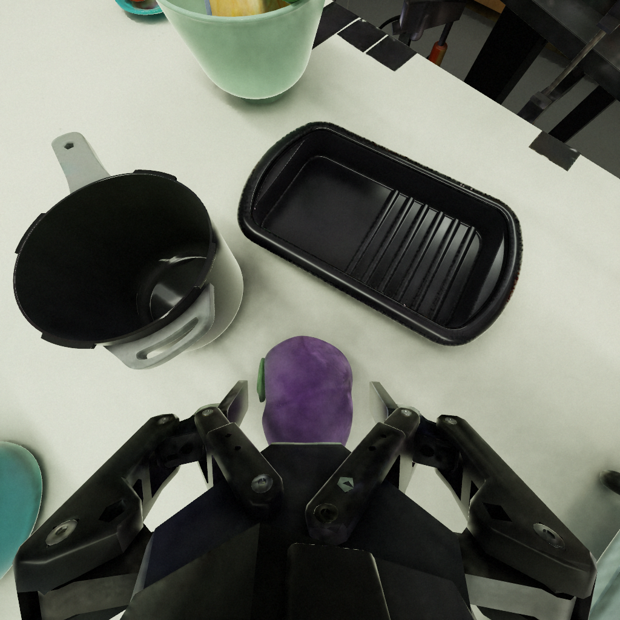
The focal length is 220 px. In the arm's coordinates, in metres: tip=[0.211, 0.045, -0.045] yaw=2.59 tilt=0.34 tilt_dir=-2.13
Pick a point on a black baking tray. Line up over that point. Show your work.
Black baking tray: pixel (427, 235)
Where the gripper would land: (308, 381)
Error right in the picture ≈ 0.121 m
Error up in the picture ≈ 0.143 m
Picture right, in the arm's axes = (cos(yaw), sin(yaw)) = (cos(2.59), sin(2.59)) = (-0.852, 0.524)
Picture up, in the arm's axes = (-sin(yaw), cos(yaw)) = (-0.524, -0.852)
Move = error right × picture right + error up × picture up = 0.121 × (-0.852, 0.524) + 0.143 × (-0.524, -0.852) = (-0.178, -0.058) m
Target = tip + move = (0.211, 0.045) + (-0.178, -0.058) = (0.033, -0.013) m
Distance to move = √((-0.178)² + (-0.058)²) = 0.187 m
Lined up to begin with (within 0.02 m)? 0.187 ≥ 0.02, so no
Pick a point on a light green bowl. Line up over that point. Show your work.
Light green bowl: pixel (248, 56)
Where the gripper would land: (308, 381)
Error right in the picture ≈ -0.053 m
Error up in the picture ≈ 0.283 m
Picture right, in the arm's axes = (cos(yaw), sin(yaw)) = (cos(2.59), sin(2.59)) = (-0.852, 0.524)
Picture up, in the arm's axes = (-sin(yaw), cos(yaw)) = (-0.524, -0.852)
Move = error right × picture right + error up × picture up = -0.053 × (-0.852, 0.524) + 0.283 × (-0.524, -0.852) = (-0.103, -0.269) m
Target = tip + move = (0.211, 0.045) + (-0.103, -0.269) = (0.108, -0.224) m
Distance to move = √((-0.103)² + (-0.269)²) = 0.288 m
Lined up to begin with (within 0.02 m)? 0.288 ≥ 0.02, so no
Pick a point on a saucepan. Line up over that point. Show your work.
Saucepan: pixel (119, 284)
Where the gripper would land: (308, 381)
Error right in the picture ≈ -0.164 m
Error up in the picture ≈ 0.083 m
Picture right, in the arm's axes = (cos(yaw), sin(yaw)) = (cos(2.59), sin(2.59)) = (-0.852, 0.524)
Picture up, in the arm's axes = (-sin(yaw), cos(yaw)) = (-0.524, -0.852)
Move = error right × picture right + error up × picture up = -0.164 × (-0.852, 0.524) + 0.083 × (-0.524, -0.852) = (0.096, -0.157) m
Target = tip + move = (0.211, 0.045) + (0.096, -0.157) = (0.307, -0.112) m
Distance to move = √(0.096² + (-0.157)²) = 0.184 m
Lined up to begin with (within 0.02 m)? 0.184 ≥ 0.02, so no
